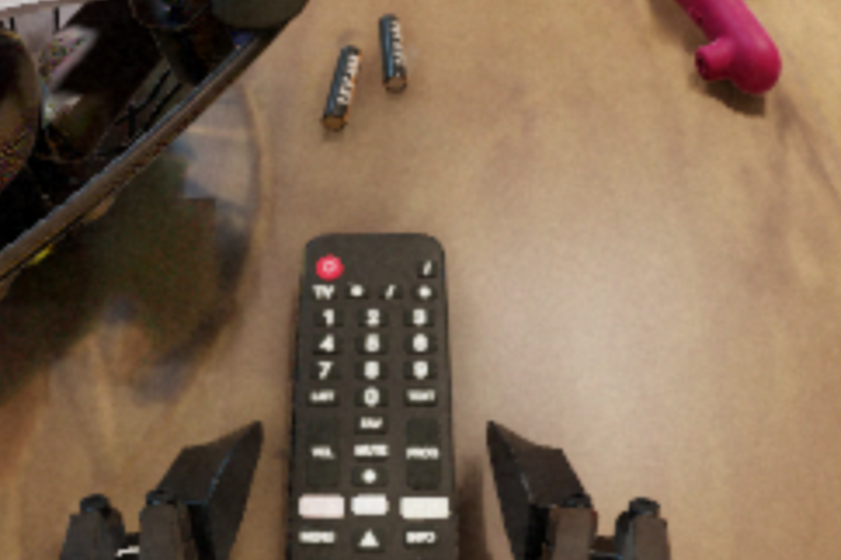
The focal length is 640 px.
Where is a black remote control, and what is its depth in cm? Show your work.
Location: (352, 380)
Edges: (291, 413), (450, 413)
Size in the image = 450 − 291 = 159 px
Real size ≈ 4.5 cm
Depth = focal length × real size / size in the image = 640 × 4.5 / 159 = 18.1 cm
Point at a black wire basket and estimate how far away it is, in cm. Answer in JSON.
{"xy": [33, 245], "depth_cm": 10.7}
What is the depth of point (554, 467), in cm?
13.8
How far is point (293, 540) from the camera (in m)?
0.163
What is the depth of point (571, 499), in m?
0.115
